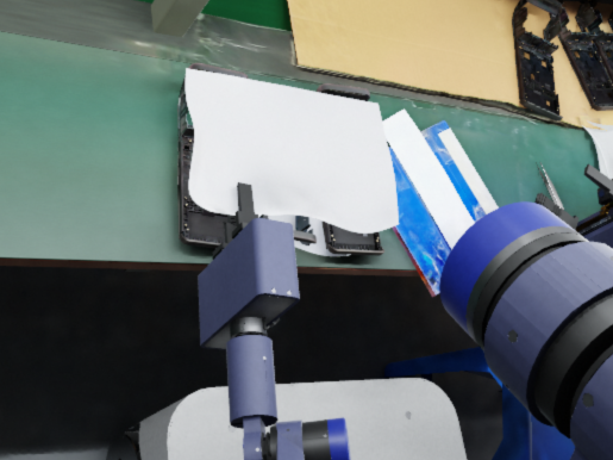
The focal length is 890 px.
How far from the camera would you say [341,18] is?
1.275 m

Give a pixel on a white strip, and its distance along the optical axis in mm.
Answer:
(437, 197), 1226 mm

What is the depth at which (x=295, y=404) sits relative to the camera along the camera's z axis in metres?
1.411

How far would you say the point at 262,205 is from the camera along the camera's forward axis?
3.241 feet

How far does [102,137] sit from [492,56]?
0.676 metres

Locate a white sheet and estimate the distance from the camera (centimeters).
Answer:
(317,145), 107.4 centimeters

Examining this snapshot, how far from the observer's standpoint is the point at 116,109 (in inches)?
40.82

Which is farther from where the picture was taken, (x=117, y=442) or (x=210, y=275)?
(x=117, y=442)

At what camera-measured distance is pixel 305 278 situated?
1892 millimetres

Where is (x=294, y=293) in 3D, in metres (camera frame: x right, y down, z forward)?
(-0.012, 0.062, 0.863)

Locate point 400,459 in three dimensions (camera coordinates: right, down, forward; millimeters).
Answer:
(155, 379, 1471)

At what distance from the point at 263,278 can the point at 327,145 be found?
28.0cm

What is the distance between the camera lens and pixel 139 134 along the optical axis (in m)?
1.041

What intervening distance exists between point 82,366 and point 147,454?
29.9 cm

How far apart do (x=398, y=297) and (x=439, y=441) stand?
521 millimetres

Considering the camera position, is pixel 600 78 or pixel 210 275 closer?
pixel 210 275

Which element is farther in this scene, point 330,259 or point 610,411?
point 330,259

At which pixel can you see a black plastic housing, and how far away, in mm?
[611,66], 1562 mm

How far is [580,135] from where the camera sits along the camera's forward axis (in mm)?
1455

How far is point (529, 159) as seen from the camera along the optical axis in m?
1.370
